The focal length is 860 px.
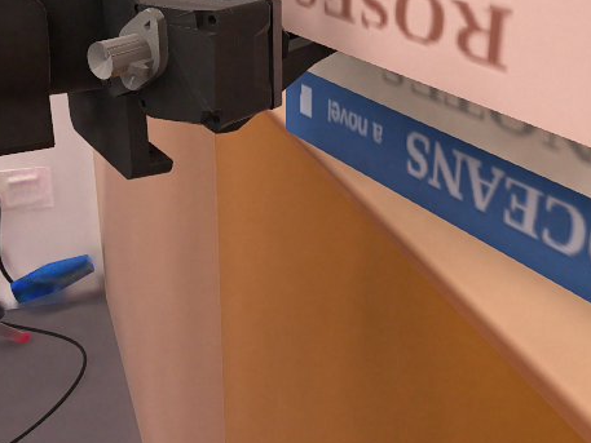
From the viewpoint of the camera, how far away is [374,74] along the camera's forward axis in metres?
0.321

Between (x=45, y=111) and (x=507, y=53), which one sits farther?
(x=45, y=111)

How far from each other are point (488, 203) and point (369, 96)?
0.214 feet

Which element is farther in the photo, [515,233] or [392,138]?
[392,138]

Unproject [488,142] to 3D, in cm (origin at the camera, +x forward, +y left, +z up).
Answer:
(27.1, -6.1, 2.5)

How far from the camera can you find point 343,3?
264 millimetres

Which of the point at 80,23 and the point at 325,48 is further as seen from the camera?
the point at 325,48

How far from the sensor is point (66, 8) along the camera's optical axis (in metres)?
0.234

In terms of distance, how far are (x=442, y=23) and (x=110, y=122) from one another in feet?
0.349

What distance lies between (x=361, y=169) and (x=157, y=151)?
0.395 ft

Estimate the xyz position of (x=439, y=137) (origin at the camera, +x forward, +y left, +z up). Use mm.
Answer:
(313, -53, 31)

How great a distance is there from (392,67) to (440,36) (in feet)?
0.083

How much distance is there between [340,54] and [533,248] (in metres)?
0.113

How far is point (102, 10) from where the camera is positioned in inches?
9.42

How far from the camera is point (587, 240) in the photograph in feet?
0.849

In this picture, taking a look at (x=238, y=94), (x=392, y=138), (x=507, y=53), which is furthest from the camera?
(x=392, y=138)

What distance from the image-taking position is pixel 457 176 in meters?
0.309

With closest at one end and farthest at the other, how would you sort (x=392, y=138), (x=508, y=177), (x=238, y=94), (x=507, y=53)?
(x=238, y=94) < (x=507, y=53) < (x=508, y=177) < (x=392, y=138)

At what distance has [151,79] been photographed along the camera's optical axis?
18.6cm

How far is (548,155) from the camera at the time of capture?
24.8cm

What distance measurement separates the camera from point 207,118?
0.185 meters

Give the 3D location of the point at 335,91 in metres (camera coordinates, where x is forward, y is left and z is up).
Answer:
(0.371, -0.017, 0.057)
